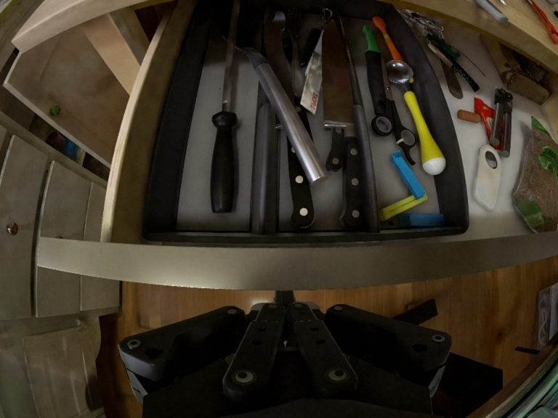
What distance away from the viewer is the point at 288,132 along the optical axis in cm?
24.9

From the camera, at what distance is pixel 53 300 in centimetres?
50.1

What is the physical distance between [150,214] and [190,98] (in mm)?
159

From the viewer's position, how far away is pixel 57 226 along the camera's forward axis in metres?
0.553

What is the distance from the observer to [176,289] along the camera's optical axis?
3.020ft

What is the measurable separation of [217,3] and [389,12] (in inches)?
11.52

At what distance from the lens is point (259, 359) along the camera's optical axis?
0.066m

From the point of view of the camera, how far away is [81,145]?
22.46 inches

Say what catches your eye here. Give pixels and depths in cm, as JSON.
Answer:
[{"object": "metal utensil handle", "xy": [311, 165], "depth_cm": 23.5}, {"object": "yellow scoop", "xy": [434, 164], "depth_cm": 24.7}, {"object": "white bottle opener", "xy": [485, 183], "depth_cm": 27.4}]

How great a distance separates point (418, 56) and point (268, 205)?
1.016ft

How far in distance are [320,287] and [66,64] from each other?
33.33 inches

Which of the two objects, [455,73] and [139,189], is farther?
[455,73]

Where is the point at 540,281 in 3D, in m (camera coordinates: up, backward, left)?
(-0.436, -0.906, -1.580)

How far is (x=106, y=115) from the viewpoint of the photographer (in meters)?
0.710

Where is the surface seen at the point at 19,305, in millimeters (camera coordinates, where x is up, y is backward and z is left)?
(-244, -366, 653)

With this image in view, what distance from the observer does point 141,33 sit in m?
0.229

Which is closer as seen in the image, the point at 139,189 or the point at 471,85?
the point at 139,189

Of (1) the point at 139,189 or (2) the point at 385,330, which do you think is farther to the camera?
(1) the point at 139,189
